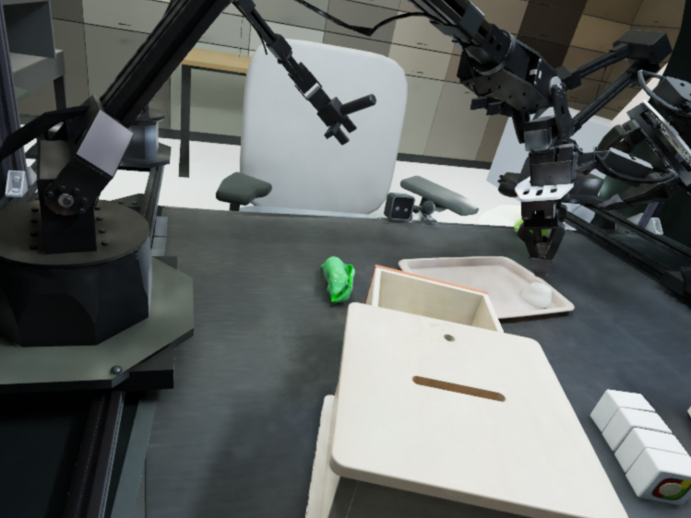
Query: As seen in the photo, which lies farther from the camera: the wooden drawer box at column 426, row 454 or the white block at column 618, row 436?
A) the white block
B) the wooden drawer box
Result: A) the white block
Query: What's the depth to the point at column 315, row 244?
A) 67.7 cm
B) 38.4 cm
Result: A) 67.7 cm
Query: Tell me how far it is between the point at column 315, row 244 and the white block at column 618, row 436.
A) 24.0 cm
B) 13.3 cm
C) 43.2 cm
D) 7.4 cm
Result: C) 43.2 cm
